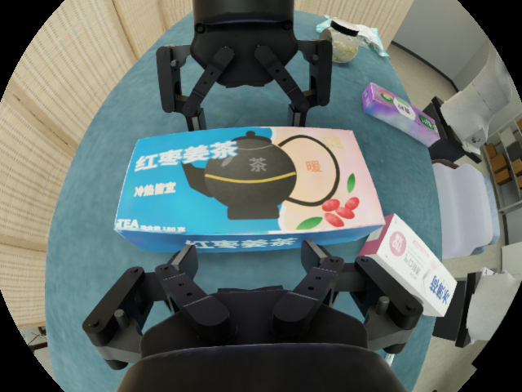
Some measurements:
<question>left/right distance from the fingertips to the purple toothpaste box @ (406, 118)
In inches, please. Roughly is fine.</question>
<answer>11 in to the right.</answer>
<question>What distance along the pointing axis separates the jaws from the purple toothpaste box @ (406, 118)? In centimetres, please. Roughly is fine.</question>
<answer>12 cm.</answer>
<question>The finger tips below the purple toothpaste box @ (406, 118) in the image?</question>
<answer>Yes.</answer>
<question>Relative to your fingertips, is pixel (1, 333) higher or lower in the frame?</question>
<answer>Lower.</answer>
